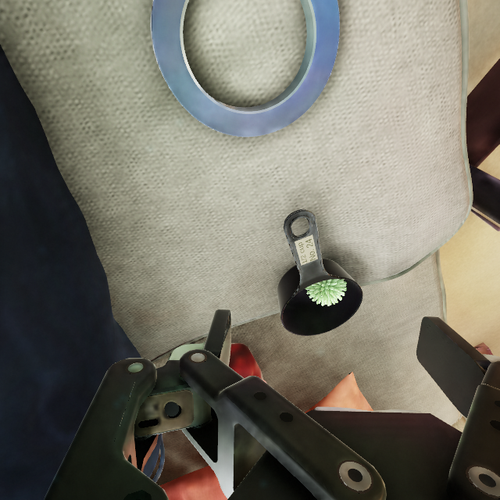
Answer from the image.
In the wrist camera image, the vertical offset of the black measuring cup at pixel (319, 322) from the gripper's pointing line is 94 millimeters down.
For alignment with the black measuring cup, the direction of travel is right.
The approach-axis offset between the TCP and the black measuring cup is 183 millimeters.
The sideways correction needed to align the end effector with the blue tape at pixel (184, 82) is 73 millimeters to the left.
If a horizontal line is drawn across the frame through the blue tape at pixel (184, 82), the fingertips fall below it.
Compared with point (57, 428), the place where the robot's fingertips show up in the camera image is higher.
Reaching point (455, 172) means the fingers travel 141 millimeters to the right, 65 millimeters up and 150 millimeters forward.
